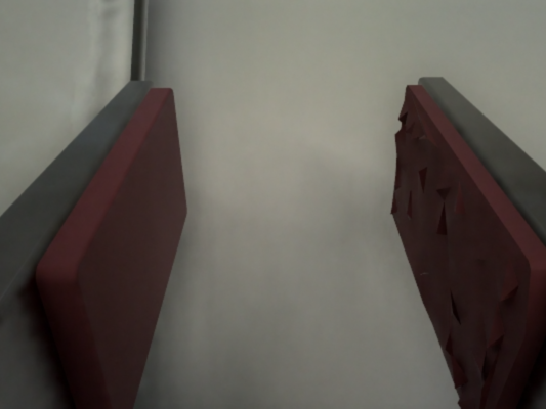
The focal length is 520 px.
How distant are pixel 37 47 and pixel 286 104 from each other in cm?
4.6

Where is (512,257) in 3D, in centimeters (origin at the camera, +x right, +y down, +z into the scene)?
(1.9, 0.4, 4.0)

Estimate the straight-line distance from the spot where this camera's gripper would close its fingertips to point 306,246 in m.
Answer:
0.025

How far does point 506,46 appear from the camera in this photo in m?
0.108

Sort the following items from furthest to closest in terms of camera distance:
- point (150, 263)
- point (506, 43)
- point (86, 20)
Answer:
point (506, 43)
point (86, 20)
point (150, 263)

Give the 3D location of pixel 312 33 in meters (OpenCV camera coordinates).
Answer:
(0.008, -0.036, 0.109)

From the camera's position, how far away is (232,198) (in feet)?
0.329

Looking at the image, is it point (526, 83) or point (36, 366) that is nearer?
point (36, 366)

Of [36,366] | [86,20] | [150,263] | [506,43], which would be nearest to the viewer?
[36,366]

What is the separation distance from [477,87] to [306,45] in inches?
1.42

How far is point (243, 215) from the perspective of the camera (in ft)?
0.326

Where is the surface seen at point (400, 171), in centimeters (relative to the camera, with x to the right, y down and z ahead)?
(1.9, -0.5, 7.7)

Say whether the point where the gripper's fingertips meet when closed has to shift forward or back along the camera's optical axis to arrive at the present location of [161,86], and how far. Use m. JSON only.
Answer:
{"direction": "forward", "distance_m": 0.027}

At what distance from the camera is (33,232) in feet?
0.135

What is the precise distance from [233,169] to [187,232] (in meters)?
0.015

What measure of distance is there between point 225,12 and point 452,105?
0.063 meters

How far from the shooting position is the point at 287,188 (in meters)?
0.101

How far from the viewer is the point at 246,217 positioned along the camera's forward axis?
99 mm

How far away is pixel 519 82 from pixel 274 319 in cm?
6.9

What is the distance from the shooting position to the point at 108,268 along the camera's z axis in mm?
45

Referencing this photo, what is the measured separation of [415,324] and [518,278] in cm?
5.7

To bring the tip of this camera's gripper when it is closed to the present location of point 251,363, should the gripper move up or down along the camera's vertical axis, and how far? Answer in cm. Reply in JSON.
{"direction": "down", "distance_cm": 3.6}

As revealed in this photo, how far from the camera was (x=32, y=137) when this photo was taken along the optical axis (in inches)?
3.26

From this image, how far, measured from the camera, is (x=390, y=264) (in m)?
0.097

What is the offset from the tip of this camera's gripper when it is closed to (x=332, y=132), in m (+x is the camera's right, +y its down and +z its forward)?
(0.010, -0.006, 0.024)

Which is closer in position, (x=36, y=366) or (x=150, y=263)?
(x=36, y=366)

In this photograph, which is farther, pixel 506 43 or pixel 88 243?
pixel 506 43
